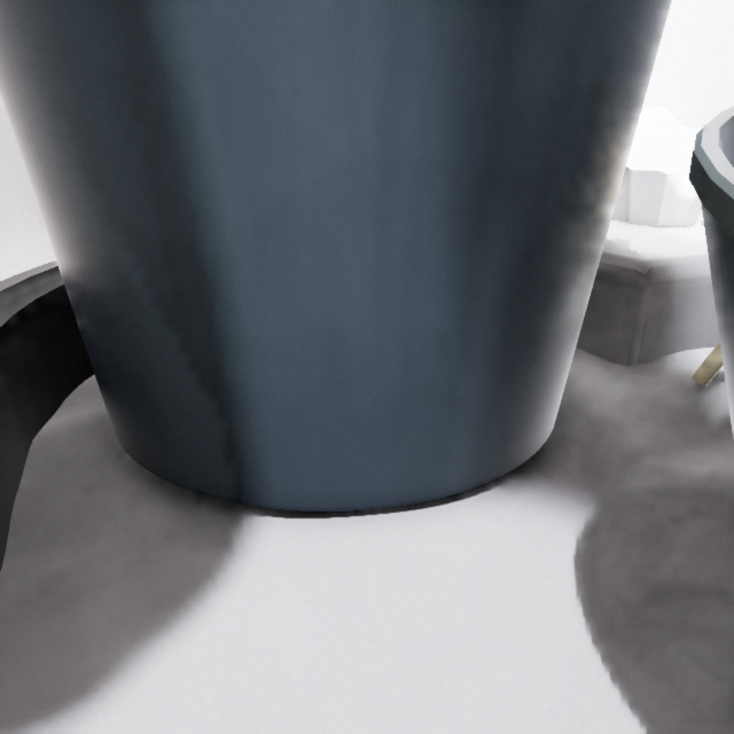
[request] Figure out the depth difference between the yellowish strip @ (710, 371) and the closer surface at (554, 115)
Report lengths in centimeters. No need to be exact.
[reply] 12 centimeters.
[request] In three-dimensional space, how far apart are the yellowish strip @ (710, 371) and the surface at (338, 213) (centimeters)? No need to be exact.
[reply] 20 centimeters.
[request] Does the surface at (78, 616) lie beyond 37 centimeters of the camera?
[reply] No.
